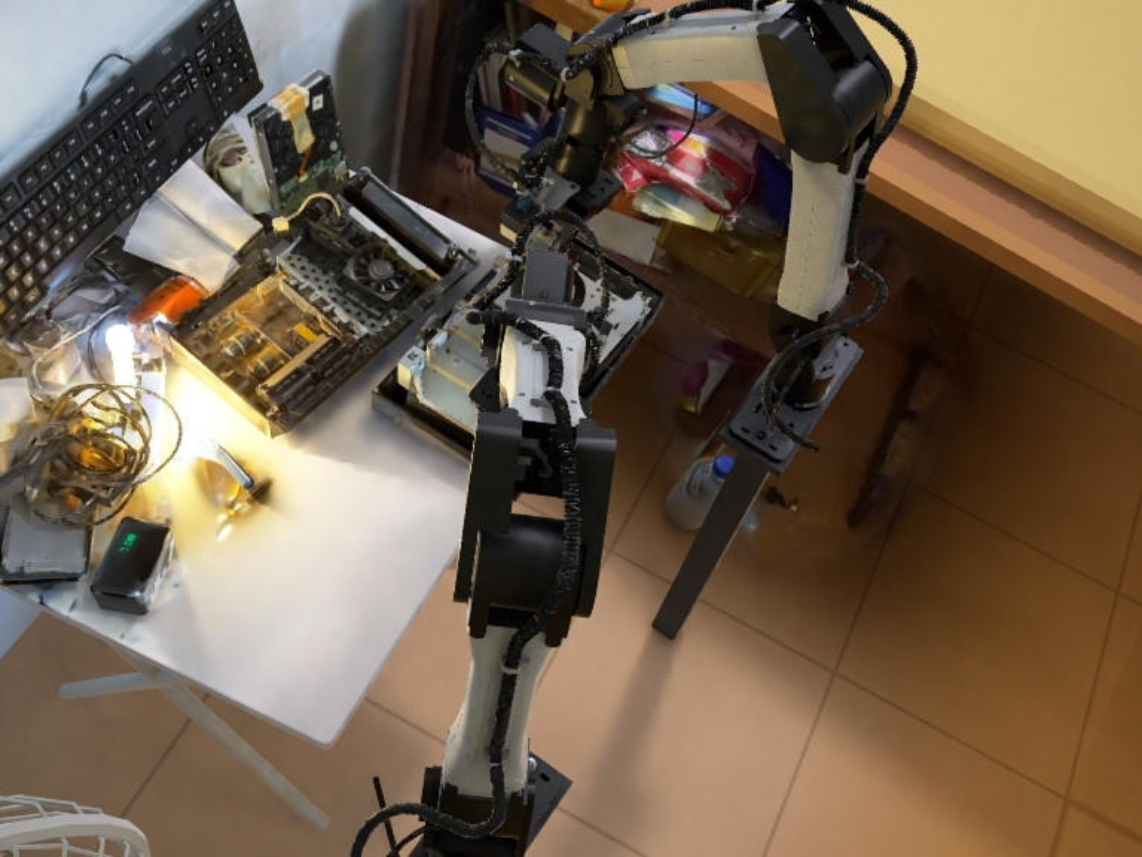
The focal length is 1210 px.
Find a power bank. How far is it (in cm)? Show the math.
Pixel: (144, 543)
Opposite edges: (114, 611), (151, 521)
Size in the image = √((151 - 114)² + (611 - 521)²) = 97 px
Real size ≈ 8.8 cm
Distance from the camera = focal length × real size / size in the image = 1210 × 8.8 / 97 = 109.8 cm
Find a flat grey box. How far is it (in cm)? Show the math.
Pixel: (42, 552)
Opposite edges: (4, 537), (92, 549)
Size in the image = √((92 - 4)² + (549 - 537)²) = 89 px
Real size ≈ 7.8 cm
Distance from the camera = focal length × real size / size in the image = 1210 × 7.8 / 89 = 106.0 cm
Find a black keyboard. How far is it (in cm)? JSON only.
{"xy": [113, 137], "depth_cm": 120.2}
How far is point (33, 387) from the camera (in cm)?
116.8
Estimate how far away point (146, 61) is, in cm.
120.4
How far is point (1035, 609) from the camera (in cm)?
207.8
